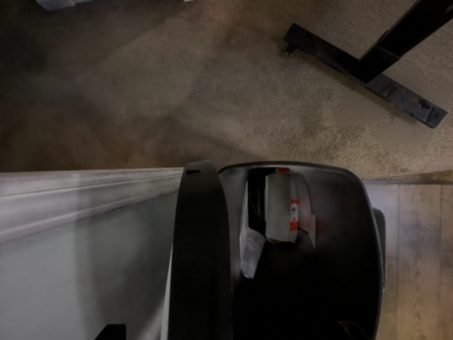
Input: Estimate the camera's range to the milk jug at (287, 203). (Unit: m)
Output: 0.626 m
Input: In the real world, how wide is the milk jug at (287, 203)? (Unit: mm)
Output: 108 mm
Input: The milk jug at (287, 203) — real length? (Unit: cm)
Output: 22.7 cm
